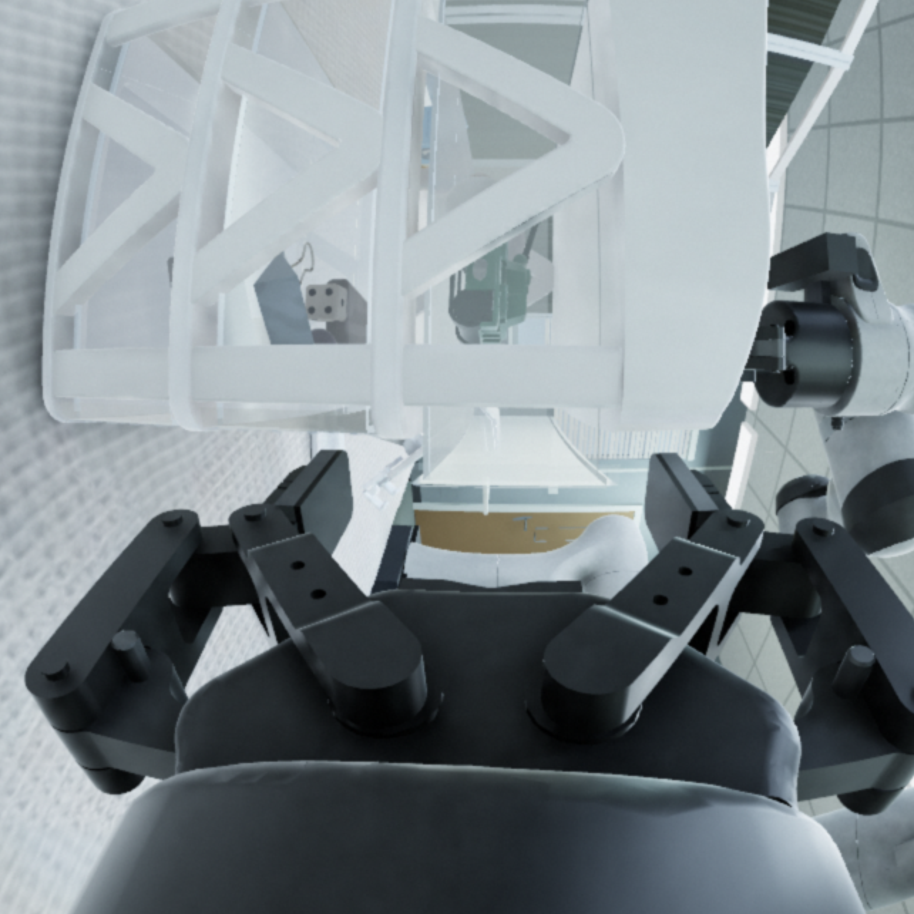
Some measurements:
<question>The point at (793, 385) sideways from the fingers: how far?</question>
<answer>right: 185 millimetres</answer>
<question>How far must the end effector travel sideways and vertically to aim directly at the point at (114, 434)?</question>
<answer>left: 152 millimetres, up: 2 millimetres</answer>
<question>lateral delta fingertips to the point at (846, 242)</question>
<answer>right: 223 millimetres</answer>
<question>how far ahead of the gripper tips is the point at (114, 434) along its axis</question>
<answer>16 millimetres</answer>
